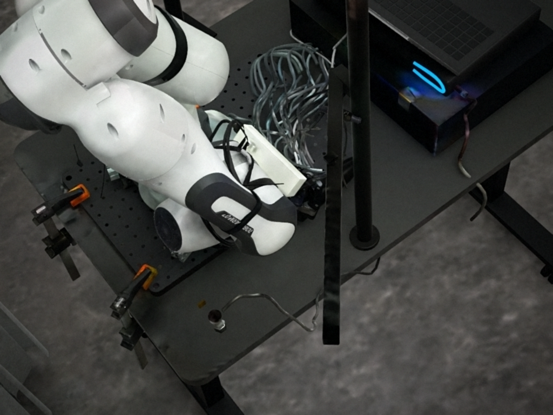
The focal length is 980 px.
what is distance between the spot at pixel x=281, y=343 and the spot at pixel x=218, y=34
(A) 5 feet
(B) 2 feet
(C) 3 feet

C

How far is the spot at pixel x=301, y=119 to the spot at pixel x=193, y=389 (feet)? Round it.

3 feet.

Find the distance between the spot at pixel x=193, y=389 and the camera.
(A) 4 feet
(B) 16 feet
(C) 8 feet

C

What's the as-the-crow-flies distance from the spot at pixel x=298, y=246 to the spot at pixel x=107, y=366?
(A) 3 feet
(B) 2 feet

A

